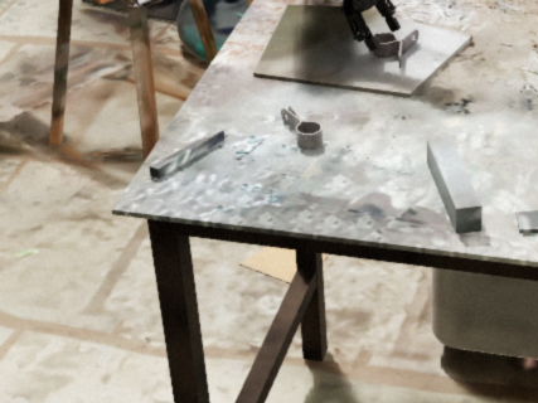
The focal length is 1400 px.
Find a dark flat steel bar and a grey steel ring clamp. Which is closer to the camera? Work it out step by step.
Dark flat steel bar: pixel (536, 219), depth ≈ 178.0 cm
Grey steel ring clamp: pixel (388, 39), depth ≈ 215.4 cm
Comparison: 178.0 < 215.4
Answer: dark flat steel bar
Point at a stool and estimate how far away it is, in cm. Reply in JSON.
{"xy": [144, 47], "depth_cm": 307.8}
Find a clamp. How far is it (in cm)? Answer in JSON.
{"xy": [308, 137], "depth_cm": 193.8}
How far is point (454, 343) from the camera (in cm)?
269.5
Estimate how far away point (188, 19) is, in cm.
374.6
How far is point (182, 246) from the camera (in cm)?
190.3
